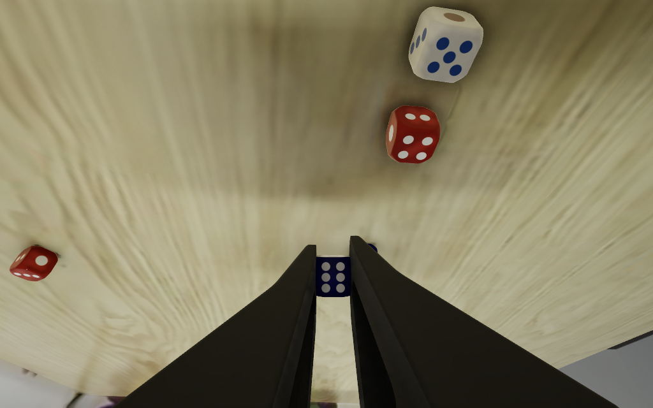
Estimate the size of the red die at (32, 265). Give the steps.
True size ≈ 1.9 cm
Edge pixels: (23, 279), (44, 248)
Size in pixels = √((44 − 23)² + (279 − 248)²) = 37 px
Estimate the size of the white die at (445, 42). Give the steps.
True size ≈ 1.8 cm
Edge pixels: (434, 80), (456, 10)
Size in pixels = √((456 − 434)² + (80 − 10)²) = 73 px
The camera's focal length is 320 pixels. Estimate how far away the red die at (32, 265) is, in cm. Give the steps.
Depth = focal length × true size / size in pixels = 320 × 1.9 / 37 = 16.4 cm
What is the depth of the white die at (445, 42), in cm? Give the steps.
Depth = focal length × true size / size in pixels = 320 × 1.8 / 73 = 7.9 cm
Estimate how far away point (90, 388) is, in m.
0.44
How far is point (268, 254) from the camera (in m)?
0.18
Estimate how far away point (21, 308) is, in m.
0.24
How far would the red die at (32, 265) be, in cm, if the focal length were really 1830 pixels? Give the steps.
Depth = focal length × true size / size in pixels = 1830 × 1.9 / 37 = 94.0 cm
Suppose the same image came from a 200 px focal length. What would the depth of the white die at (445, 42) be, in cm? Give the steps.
Depth = focal length × true size / size in pixels = 200 × 1.8 / 73 = 4.9 cm
